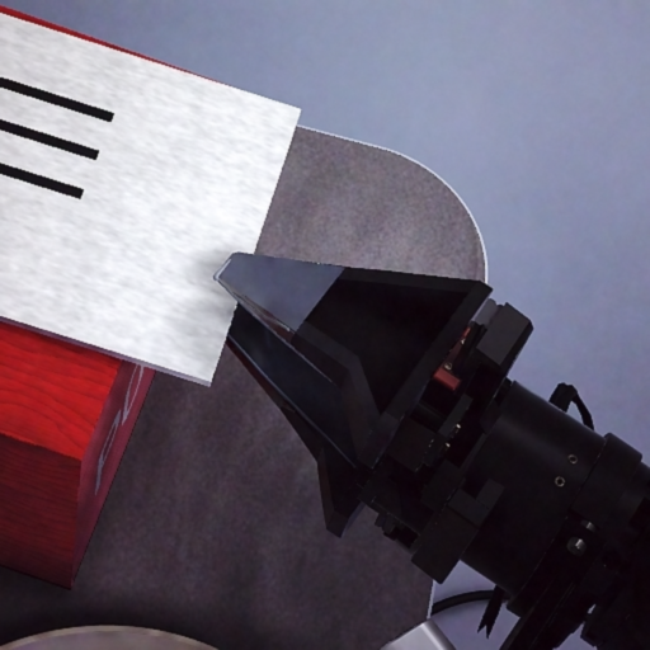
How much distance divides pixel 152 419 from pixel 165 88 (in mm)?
160

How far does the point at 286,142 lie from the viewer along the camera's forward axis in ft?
1.838

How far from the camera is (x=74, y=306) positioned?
520mm

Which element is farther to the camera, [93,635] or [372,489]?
[93,635]

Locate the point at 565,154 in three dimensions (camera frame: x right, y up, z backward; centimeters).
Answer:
(24.8, 17.6, -167.2)

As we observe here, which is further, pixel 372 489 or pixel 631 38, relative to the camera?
pixel 631 38

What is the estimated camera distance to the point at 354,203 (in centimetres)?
72.6

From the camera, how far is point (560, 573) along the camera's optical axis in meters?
0.484

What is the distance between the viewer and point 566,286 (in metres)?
1.604

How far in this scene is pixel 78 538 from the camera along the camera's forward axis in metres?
0.584

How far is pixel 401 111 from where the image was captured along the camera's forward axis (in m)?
1.662

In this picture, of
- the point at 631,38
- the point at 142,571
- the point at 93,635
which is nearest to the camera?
the point at 93,635

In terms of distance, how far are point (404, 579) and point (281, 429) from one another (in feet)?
0.262

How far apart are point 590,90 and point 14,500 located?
1.259m

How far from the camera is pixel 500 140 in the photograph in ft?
5.467

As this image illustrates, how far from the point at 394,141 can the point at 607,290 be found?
26.1 cm

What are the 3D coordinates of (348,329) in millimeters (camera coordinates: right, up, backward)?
(7, -1, -505)

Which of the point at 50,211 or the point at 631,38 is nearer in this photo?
the point at 50,211

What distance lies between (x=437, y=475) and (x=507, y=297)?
1.117 m

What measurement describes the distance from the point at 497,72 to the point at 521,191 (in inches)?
5.62

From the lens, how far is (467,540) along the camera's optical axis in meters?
0.487

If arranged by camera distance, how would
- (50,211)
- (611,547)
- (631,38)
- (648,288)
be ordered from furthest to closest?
(631,38), (648,288), (50,211), (611,547)

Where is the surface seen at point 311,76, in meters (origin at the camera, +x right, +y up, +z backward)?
(-0.014, 0.254, -1.662)
